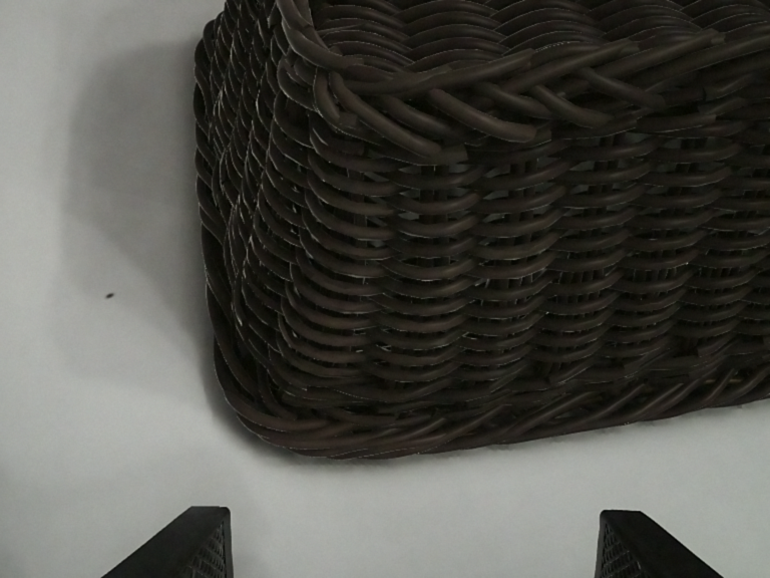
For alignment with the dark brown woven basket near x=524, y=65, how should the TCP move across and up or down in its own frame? Right 20 millimetres, then up 73 millimetres
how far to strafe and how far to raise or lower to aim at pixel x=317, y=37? Left 19 millimetres, then up 78 millimetres
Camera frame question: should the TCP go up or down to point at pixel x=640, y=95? Up
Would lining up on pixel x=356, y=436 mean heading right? No
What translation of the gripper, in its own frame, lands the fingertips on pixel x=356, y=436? Left 14 millimetres, then down 17 millimetres, then forward 77 millimetres
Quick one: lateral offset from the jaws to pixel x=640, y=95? Right 43 millimetres
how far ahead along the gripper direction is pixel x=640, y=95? 51 millimetres
